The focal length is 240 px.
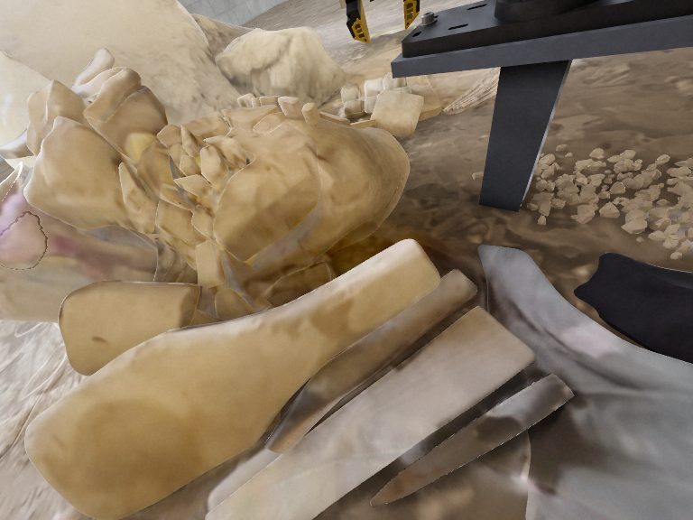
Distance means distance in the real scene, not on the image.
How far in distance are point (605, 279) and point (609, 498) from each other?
0.505 ft

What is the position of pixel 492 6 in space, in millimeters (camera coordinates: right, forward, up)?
(114, 189, 198)

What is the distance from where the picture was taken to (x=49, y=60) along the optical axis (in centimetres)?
43.3

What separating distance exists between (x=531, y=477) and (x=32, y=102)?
450mm

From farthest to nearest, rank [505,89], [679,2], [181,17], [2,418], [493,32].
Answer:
[181,17]
[2,418]
[505,89]
[493,32]
[679,2]

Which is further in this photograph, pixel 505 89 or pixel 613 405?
pixel 505 89

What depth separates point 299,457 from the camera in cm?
19.0

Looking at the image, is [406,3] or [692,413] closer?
[692,413]

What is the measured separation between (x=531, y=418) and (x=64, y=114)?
39.5 cm

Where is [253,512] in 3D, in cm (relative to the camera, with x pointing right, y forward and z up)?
(-7.0, 18.2, -19.0)

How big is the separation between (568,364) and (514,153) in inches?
7.29

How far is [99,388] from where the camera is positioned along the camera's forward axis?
0.186m

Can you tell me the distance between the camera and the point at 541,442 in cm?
15.3

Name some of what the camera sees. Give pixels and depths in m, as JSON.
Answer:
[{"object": "tan wooden paddle", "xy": [137, 451], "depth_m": 0.197}]

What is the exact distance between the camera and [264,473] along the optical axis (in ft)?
0.632

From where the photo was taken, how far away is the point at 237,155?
0.179 metres

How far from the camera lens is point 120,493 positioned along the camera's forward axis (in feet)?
0.659

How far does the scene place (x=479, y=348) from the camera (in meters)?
0.177
